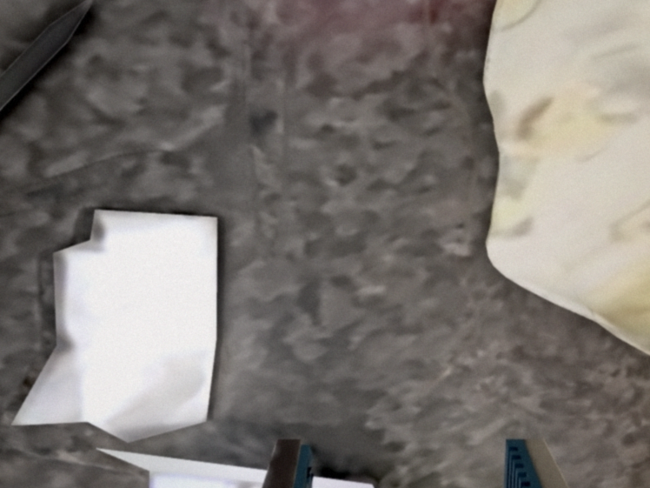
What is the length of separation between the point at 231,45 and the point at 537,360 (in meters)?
0.190

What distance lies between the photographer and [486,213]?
12.94 inches

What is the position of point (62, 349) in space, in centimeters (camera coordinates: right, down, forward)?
(-11.3, 4.5, 36.5)

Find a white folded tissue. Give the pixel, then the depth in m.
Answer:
[132,279], 0.345 m

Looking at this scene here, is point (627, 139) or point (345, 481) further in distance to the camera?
point (345, 481)

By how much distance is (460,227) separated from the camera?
0.332 m

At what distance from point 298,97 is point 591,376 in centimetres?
18.4

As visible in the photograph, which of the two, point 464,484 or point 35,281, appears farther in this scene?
point 464,484

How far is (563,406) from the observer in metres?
0.381

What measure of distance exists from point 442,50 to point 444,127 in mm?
29

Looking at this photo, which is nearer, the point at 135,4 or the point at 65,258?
the point at 135,4

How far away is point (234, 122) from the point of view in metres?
0.312

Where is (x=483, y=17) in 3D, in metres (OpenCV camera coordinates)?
(0.055, -0.078, 0.288)

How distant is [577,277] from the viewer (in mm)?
333

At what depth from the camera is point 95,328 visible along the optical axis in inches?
14.11

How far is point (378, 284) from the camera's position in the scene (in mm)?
348

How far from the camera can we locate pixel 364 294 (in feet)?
1.153

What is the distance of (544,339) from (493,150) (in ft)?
0.315
